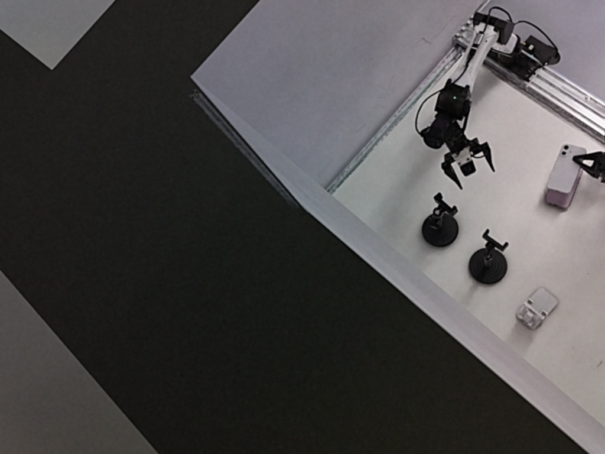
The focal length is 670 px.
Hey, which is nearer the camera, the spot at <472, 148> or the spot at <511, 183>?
spot at <472, 148>
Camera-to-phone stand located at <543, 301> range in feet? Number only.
6.5
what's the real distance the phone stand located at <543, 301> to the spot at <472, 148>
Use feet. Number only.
1.7
